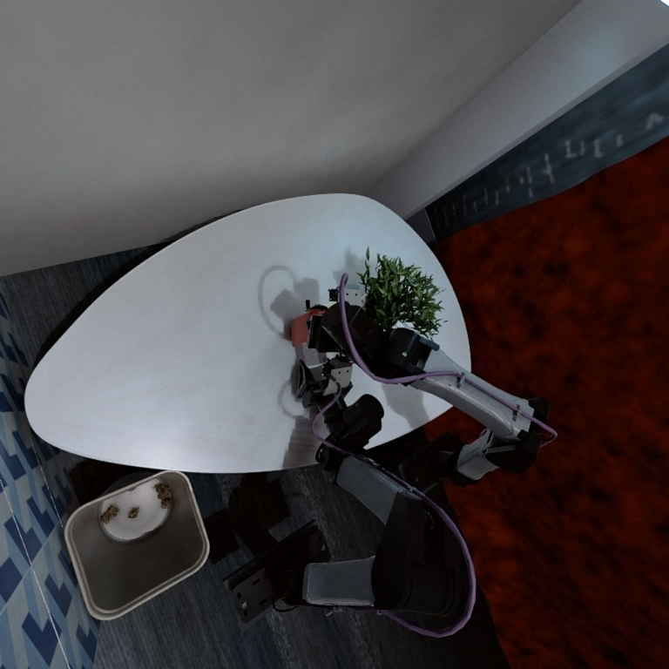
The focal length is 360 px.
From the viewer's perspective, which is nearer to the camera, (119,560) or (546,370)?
(119,560)

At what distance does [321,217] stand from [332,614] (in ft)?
3.758

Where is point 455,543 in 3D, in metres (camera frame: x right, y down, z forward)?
(0.155, 0.269, 0.462)

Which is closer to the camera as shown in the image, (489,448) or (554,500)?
(489,448)

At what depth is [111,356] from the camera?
660 mm

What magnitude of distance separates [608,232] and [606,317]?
0.192 meters

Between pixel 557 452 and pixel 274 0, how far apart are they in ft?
3.937

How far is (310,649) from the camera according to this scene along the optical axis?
1022 mm

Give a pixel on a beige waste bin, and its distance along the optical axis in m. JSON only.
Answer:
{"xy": [160, 539], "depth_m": 0.836}

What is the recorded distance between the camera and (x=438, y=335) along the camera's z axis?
106.7 centimetres

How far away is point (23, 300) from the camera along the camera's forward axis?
0.842 metres

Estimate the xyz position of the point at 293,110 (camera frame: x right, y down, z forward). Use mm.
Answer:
(-76, -414, 663)

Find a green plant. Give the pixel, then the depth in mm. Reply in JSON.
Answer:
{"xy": [384, 296], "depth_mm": 754}

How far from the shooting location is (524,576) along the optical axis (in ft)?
4.139

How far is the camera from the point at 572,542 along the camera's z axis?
1.082m

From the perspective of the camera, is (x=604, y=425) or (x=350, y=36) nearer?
(x=350, y=36)

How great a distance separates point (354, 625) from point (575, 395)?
937 millimetres

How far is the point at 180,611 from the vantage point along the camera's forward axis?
2.917 ft

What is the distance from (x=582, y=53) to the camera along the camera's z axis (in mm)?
715
